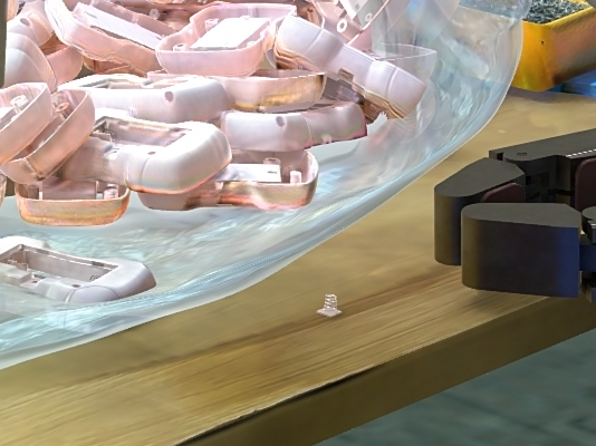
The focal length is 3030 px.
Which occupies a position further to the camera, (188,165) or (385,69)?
(385,69)

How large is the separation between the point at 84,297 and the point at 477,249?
0.565 ft

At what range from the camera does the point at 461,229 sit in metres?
1.32

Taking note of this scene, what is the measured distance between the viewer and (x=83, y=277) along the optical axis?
136.0cm

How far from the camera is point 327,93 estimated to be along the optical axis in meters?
1.57

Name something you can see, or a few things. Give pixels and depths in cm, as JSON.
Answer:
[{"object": "plastic housing", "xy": [106, 278], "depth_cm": 133.5}]

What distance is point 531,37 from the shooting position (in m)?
1.63

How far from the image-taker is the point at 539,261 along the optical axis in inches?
51.47

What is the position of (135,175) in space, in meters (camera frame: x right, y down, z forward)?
(-0.077, -0.023, 1.439)

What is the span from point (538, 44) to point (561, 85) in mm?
37

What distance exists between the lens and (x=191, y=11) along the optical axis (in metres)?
1.65

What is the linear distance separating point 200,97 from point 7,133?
0.11 metres

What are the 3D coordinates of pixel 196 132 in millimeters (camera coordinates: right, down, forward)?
(-49, -44, 1458)

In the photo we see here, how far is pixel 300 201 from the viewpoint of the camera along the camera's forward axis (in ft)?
4.78

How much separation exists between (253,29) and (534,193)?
260 millimetres

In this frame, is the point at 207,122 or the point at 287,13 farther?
the point at 287,13

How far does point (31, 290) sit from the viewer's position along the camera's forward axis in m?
1.33
